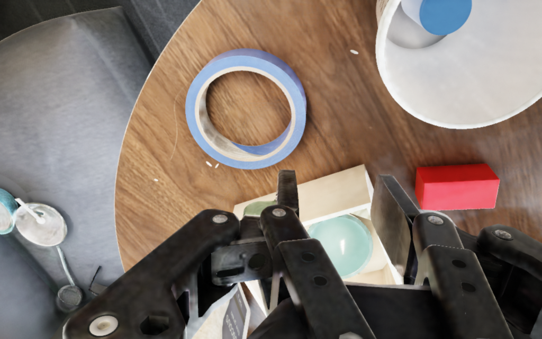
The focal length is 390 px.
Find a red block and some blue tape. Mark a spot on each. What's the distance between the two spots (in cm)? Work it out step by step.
Red block: at (481, 183), depth: about 32.1 cm
Blue tape: at (295, 128), depth: about 31.7 cm
Difference across the image: about 15.9 cm
Depth difference = 32.1 - 31.7 = 0.4 cm
Total distance = sqrt(difference across the image^2 + depth difference^2) = sqrt(15.9^2 + 0.4^2) = 15.9 cm
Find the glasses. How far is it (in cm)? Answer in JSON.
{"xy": [92, 288], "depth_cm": 138.1}
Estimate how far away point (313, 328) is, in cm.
7.6
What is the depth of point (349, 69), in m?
0.313
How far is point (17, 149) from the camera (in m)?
1.157
